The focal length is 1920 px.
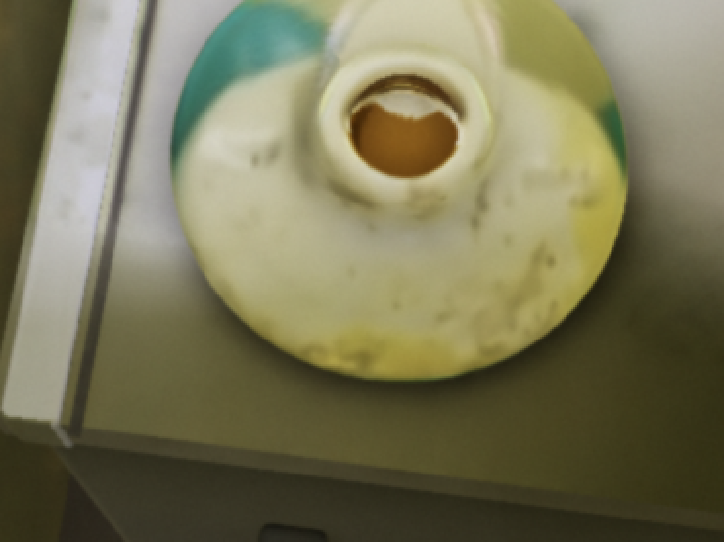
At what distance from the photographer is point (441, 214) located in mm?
459

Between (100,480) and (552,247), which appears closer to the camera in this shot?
(552,247)

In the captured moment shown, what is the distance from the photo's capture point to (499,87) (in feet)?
1.56

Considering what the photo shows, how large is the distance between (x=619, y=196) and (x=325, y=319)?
0.262 ft

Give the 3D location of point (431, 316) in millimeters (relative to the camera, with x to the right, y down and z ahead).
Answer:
(17, 11, 462)

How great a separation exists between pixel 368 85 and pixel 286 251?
0.04 meters

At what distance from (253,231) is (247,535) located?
182 mm

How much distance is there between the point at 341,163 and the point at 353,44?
41 millimetres

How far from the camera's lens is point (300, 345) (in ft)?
1.52

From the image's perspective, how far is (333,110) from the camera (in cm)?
45.4

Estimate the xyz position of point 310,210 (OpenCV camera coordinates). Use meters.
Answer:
(-0.012, -0.015, 0.466)

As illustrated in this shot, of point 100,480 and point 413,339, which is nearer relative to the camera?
point 413,339

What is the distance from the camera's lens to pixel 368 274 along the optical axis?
462 mm

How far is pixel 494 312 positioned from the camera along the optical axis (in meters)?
0.46

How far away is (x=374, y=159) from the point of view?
0.47 m

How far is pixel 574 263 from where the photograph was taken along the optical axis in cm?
46.9

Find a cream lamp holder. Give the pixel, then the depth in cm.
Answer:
[474,188], 46.0 cm
